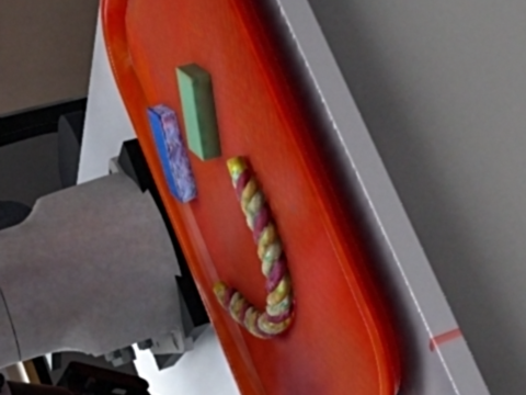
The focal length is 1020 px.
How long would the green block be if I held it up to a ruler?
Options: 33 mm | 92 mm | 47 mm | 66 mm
66 mm

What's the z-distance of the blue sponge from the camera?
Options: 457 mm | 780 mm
780 mm

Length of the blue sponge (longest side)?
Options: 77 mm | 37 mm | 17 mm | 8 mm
77 mm

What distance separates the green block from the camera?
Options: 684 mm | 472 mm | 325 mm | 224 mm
684 mm

